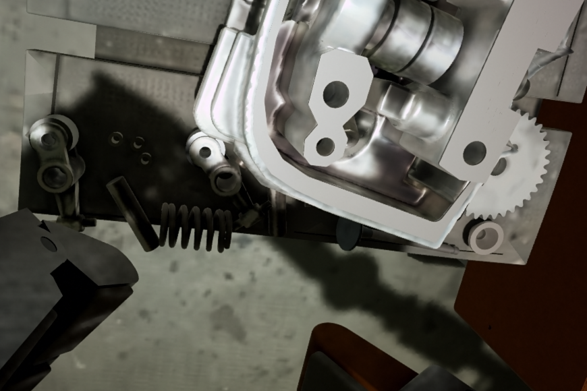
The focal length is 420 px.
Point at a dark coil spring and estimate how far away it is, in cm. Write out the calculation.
Location: (170, 209)
Endpoints: (160, 224), (232, 232)
Apparent size = √((232 - 160)² + (232 - 224)²) = 72 px
Physical size ≈ 3.6 cm
Depth = focal length · physical size / apparent size = 420 · 3.6 / 72 = 21.0 cm
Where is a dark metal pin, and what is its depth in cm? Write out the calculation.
Location: (118, 191)
Endpoints: (113, 179), (154, 249)
Apparent size = √((154 - 113)² + (249 - 179)²) = 81 px
Physical size ≈ 4.4 cm
Depth = focal length · physical size / apparent size = 420 · 4.4 / 81 = 22.8 cm
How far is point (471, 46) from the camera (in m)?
0.138
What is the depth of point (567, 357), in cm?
34.6
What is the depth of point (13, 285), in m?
0.079
